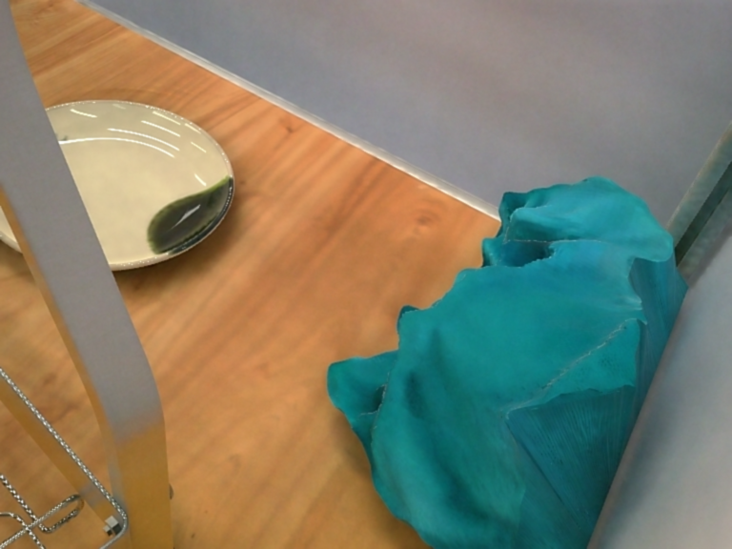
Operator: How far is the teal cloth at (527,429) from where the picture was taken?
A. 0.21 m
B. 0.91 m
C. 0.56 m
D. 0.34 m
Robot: D.
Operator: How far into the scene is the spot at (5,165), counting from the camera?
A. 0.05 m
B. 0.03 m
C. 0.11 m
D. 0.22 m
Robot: D.
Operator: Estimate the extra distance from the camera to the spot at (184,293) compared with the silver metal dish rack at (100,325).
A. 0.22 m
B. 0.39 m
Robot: A.
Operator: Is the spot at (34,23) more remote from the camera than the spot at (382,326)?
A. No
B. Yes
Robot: B.
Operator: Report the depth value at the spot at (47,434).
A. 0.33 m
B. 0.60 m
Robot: A.
